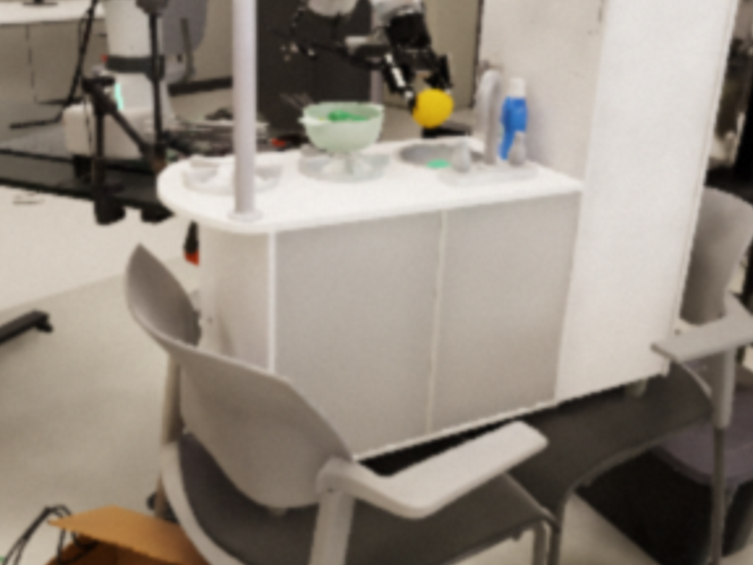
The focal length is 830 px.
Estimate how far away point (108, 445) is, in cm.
206.9
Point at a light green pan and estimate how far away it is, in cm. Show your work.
Position in the image: (317, 129)
Endpoints: (305, 126), (381, 126)
Size in pixels = 381 − 305 = 76 px
True size ≈ 11.0 cm
Depth = focal length × true size ÷ size in pixels = 830 × 11.0 ÷ 76 = 120.1 cm
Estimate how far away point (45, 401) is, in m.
2.250
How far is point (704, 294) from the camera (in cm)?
142.8
